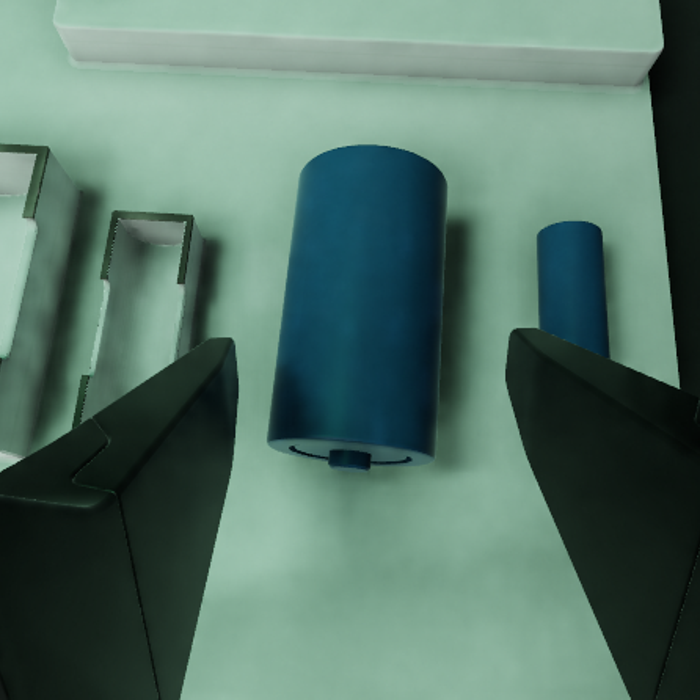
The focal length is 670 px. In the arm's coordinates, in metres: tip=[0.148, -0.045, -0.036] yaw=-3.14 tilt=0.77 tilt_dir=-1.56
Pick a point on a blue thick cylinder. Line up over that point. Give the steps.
Blue thick cylinder: pixel (344, 218)
Spot straight below the gripper: (370, 368)
Offset right in the image ≈ -0.004 m
Offset up in the image ≈ 0.030 m
Image right, in the arm's axes = (cos(yaw), sin(yaw)) = (cos(-3.14), sin(-3.14)) = (-1.000, -0.002)
Image up, in the arm's axes = (-sin(yaw), cos(yaw)) = (0.002, -1.000)
Move = offset right × image right + offset up × image up = -0.004 × (-1.000, -0.002) + 0.030 × (0.002, -1.000) = (0.004, -0.030) m
Goal = tip + move = (0.148, -0.045) + (0.004, -0.030) = (0.152, -0.075) m
Length of the move = √(0.004² + (-0.030)²) = 0.030 m
Already lined up (within 0.02 m)? 0.030 ≥ 0.02, so no
